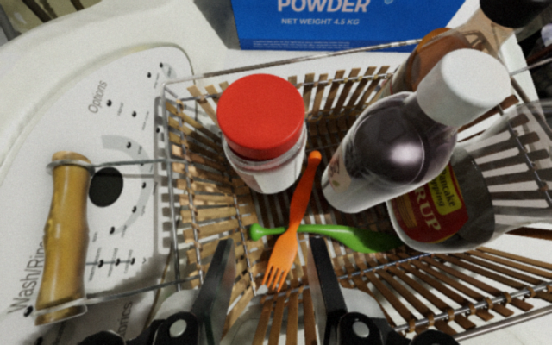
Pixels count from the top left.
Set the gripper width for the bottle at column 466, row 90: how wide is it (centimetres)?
5.7 centimeters
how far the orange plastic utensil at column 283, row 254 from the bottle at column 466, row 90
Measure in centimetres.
19.5 centimeters
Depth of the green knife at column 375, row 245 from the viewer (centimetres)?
24.5 centimeters
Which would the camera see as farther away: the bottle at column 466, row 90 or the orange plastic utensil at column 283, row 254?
The orange plastic utensil
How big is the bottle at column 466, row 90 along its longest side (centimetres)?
16.8 centimeters
